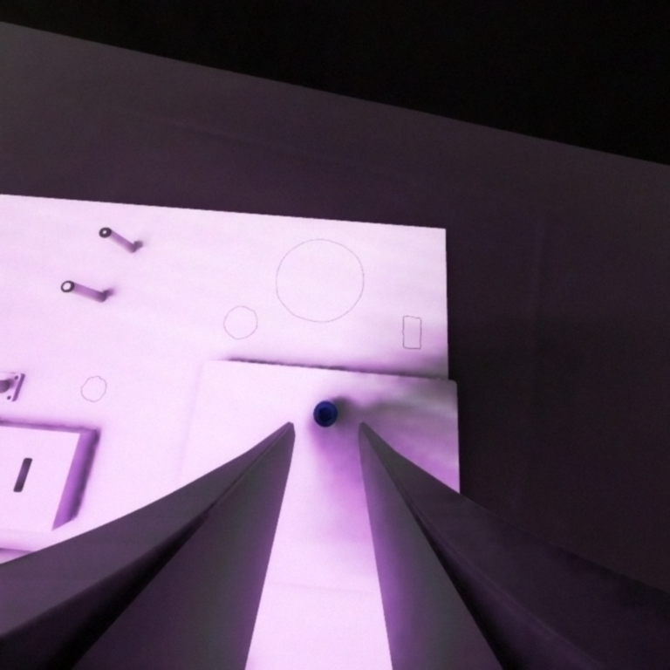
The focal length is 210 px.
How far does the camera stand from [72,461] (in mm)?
118

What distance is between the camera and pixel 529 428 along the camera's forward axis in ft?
0.445

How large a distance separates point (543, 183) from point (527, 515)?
0.246 meters

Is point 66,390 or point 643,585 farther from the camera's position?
point 66,390

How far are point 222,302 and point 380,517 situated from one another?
146mm

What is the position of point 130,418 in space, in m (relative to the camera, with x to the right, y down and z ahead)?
(-0.128, 0.052, 0.130)

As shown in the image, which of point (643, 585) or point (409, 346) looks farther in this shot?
point (409, 346)

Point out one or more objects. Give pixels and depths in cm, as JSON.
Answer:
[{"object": "small blue cylinder", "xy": [325, 410], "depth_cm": 10.9}]

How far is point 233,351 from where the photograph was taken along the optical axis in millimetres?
139

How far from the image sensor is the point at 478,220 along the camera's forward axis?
0.166 m

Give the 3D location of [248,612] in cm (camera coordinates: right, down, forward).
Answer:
(-2.3, 7.3, 5.5)

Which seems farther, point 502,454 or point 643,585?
point 502,454

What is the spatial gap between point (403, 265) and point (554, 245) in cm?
12.2

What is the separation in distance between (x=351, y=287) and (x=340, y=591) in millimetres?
177

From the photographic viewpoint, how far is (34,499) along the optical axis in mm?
114

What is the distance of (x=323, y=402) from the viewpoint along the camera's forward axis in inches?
4.16

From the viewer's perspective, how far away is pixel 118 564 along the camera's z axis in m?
0.024

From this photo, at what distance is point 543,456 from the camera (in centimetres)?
13.2
